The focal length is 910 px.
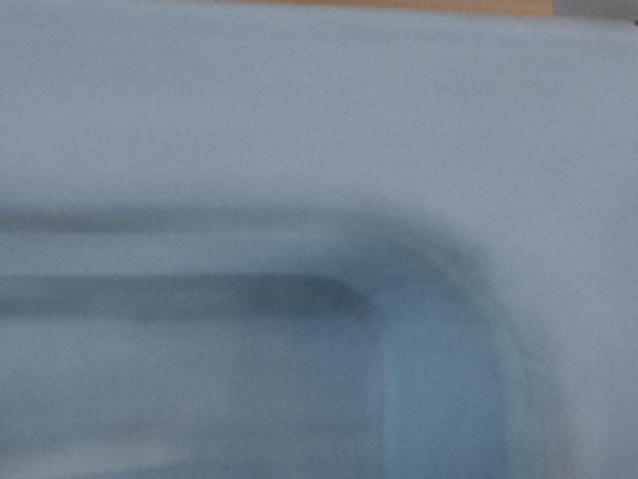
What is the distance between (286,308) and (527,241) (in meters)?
0.059

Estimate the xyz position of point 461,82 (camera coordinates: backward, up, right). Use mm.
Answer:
(-111, 19, 17)

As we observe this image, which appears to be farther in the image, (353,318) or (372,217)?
(353,318)

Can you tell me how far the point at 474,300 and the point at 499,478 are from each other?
2.5cm

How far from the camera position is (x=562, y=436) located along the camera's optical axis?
0.114 m

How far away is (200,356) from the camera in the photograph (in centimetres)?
15.8

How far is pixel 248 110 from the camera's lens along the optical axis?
105 mm

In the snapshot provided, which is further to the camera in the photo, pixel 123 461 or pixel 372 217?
pixel 123 461

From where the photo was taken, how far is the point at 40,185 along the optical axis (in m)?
0.100

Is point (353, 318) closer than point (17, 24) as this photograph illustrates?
No

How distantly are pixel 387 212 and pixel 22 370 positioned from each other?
0.250ft

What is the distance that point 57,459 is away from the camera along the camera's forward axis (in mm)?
153

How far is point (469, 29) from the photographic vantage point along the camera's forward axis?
11.1cm

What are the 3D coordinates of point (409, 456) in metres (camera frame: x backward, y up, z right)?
(-0.156, -0.037, 0.016)

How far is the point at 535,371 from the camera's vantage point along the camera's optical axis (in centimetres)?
11.4

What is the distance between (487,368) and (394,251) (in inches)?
0.80

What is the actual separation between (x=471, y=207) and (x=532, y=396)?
0.025 metres

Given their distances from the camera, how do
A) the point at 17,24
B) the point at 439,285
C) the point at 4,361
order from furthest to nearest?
the point at 4,361 > the point at 439,285 > the point at 17,24

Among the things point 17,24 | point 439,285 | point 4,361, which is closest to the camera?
point 17,24

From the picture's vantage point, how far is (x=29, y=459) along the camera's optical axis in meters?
0.152

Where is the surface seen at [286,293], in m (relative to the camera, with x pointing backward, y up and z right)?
(-0.160, -0.010, -0.006)

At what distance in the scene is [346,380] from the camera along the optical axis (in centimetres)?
16.4
